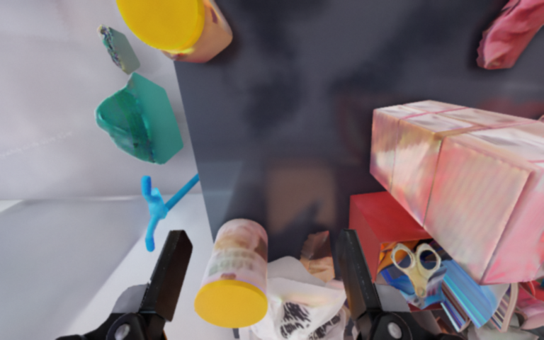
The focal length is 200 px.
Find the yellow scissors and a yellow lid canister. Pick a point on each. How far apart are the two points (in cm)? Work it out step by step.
Yellow scissors: at (421, 277), depth ≈ 25.7 cm
Yellow lid canister: at (229, 259), depth ≈ 29.2 cm
Gap across the image ≈ 25.3 cm
Depth gap = 29.2 - 25.7 = 3.5 cm
Total distance = √(gap across the image² + depth gap²) = √(25.3² + 3.5²) = 25.5 cm
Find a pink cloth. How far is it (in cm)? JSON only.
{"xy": [521, 20], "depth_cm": 22.7}
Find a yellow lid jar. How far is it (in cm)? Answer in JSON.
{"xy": [211, 42], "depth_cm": 19.4}
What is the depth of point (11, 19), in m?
0.849
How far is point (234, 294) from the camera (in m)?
0.263
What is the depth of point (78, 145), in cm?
110.0
